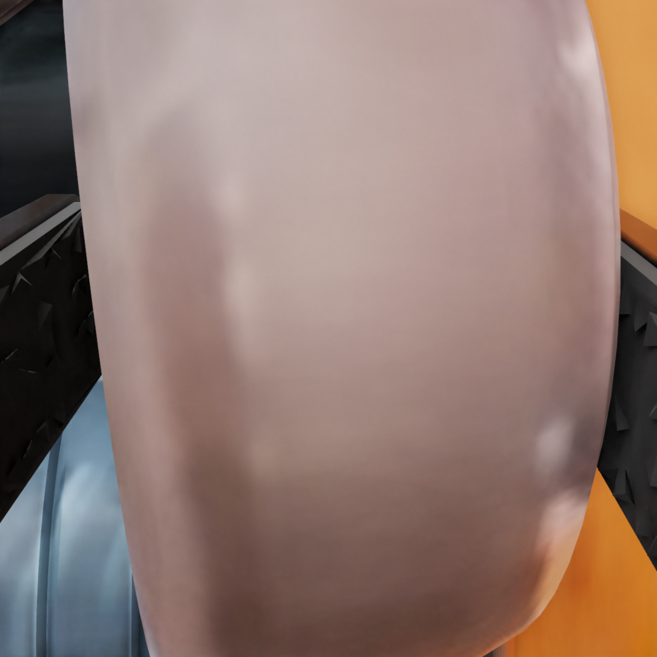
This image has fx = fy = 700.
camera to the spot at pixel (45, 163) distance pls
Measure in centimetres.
16.4 centimetres

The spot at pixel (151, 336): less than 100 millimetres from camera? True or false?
true

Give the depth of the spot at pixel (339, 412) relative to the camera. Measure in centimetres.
5.1 centimetres

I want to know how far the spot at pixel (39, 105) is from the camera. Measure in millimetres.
163 millimetres

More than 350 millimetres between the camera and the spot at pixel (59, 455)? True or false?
false

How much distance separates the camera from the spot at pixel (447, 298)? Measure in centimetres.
5.1 centimetres

